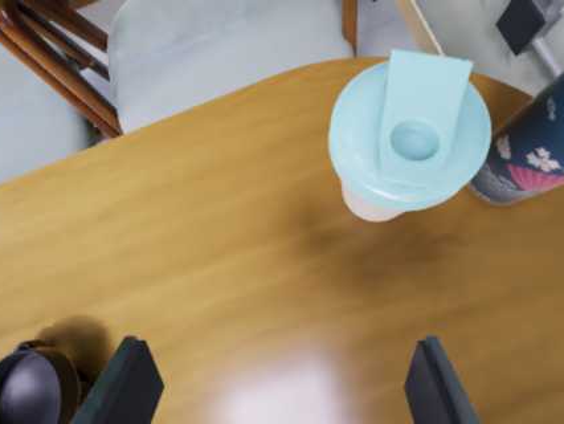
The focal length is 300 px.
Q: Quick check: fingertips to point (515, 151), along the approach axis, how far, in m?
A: about 0.148m
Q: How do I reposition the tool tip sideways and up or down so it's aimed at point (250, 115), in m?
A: 0.049m to the left / 0.015m up
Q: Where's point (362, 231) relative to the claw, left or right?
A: right
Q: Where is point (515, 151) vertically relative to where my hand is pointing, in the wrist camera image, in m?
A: 0.024m up
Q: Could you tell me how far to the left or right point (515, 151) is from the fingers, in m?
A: 0.164m to the right
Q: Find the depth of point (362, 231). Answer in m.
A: about 0.308m
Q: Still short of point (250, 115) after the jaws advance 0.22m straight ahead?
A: yes
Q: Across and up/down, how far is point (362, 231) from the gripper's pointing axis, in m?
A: 0.070m to the right / 0.075m down
